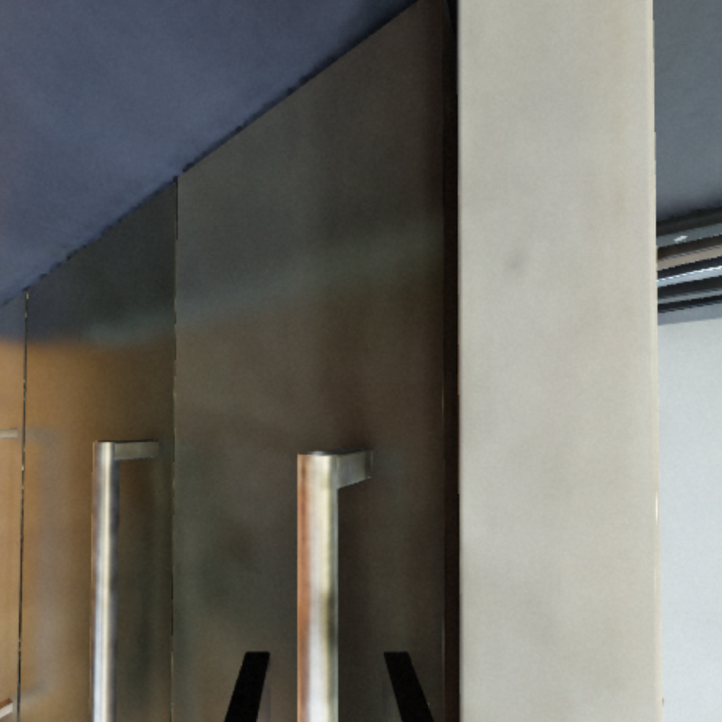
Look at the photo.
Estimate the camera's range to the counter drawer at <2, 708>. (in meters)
0.239

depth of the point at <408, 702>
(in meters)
0.062

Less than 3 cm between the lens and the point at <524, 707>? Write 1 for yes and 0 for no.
0

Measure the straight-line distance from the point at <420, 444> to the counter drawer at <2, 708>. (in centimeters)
57.9

